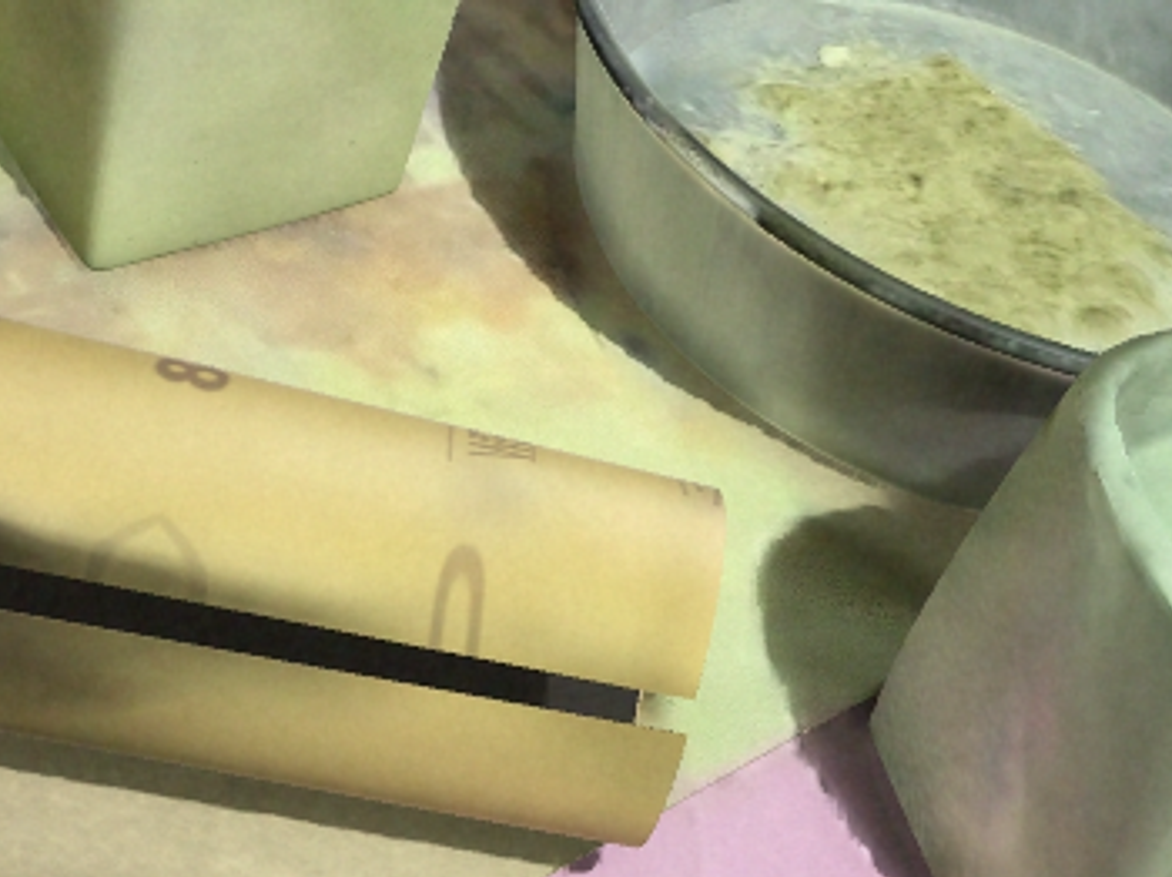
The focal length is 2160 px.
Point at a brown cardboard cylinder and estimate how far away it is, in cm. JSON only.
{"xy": [35, 473], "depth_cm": 34.6}
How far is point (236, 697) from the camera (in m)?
0.348
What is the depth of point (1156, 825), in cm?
34.0
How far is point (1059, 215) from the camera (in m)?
0.530
